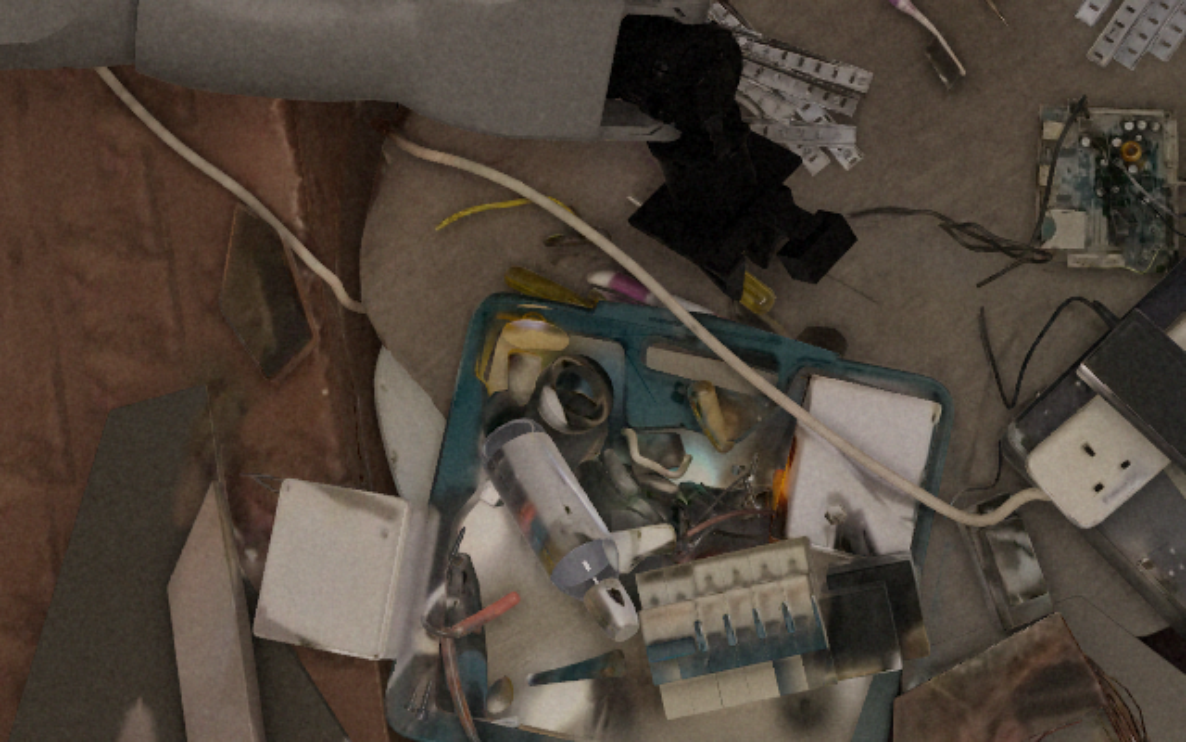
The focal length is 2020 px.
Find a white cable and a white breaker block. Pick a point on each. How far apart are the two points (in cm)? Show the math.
White cable: pixel (866, 459), depth ≈ 133.4 cm
White breaker block: pixel (742, 618), depth ≈ 128.6 cm
Gap across the image ≈ 13.1 cm
Depth gap = 133.4 - 128.6 = 4.8 cm
Straight-line distance = √(gap across the image² + depth gap²) = √(13.1² + 4.8²) = 14.0 cm
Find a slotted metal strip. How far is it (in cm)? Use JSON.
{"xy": [771, 132], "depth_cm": 143.5}
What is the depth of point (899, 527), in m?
1.341
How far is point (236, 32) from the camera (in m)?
1.139
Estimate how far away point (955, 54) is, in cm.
142.4
